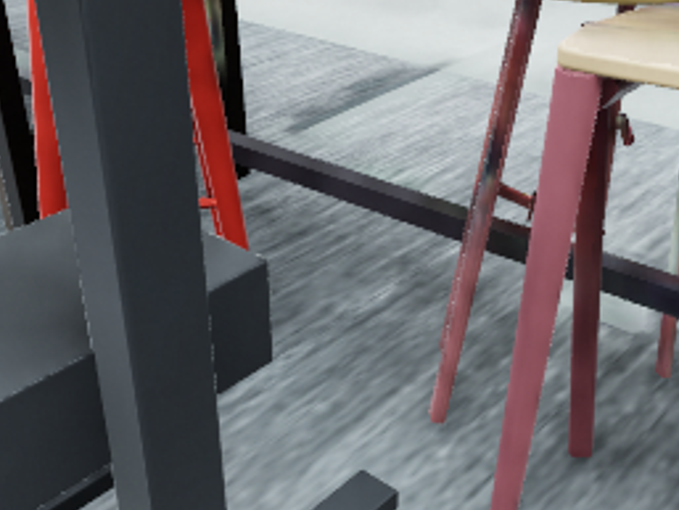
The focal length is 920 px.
The distance from the camera to pixel x=408, y=91 is 8.6 feet.
Pixel x=624, y=310 appears at a camera distance of 5.3 feet.
The photo places pixel x=202, y=125 at a depth of 4.5 feet.
Between pixel x=281, y=112 and pixel x=630, y=453, the one lying at greater depth is pixel x=281, y=112.
From where the picture was taken, pixel x=299, y=268 is about 5.7 feet away.
Pixel x=627, y=239 appears at a camera distance of 6.0 feet.
